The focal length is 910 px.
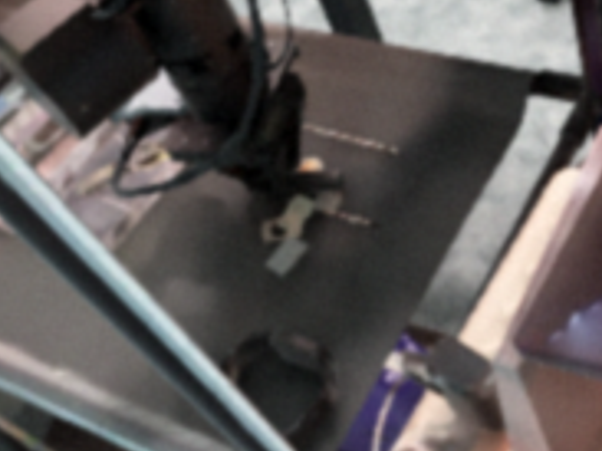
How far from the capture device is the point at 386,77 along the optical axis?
0.729 m

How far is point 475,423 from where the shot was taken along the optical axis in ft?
1.547

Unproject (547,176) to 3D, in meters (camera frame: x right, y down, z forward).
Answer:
(0.168, -0.034, 0.599)

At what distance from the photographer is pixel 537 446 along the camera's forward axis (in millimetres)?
392

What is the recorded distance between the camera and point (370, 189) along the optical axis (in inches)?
26.61

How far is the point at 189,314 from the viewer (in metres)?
0.668

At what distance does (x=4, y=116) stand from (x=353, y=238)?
396 millimetres

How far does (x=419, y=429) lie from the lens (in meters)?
0.500

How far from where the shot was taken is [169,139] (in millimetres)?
619

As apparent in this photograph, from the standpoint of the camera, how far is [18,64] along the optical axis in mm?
509

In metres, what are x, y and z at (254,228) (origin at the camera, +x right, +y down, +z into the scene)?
(-0.032, 0.002, 0.694)

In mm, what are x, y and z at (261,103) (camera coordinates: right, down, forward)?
(-24, -80, 609)

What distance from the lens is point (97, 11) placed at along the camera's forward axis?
1.685 feet

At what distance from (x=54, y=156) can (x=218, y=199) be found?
17.8 centimetres
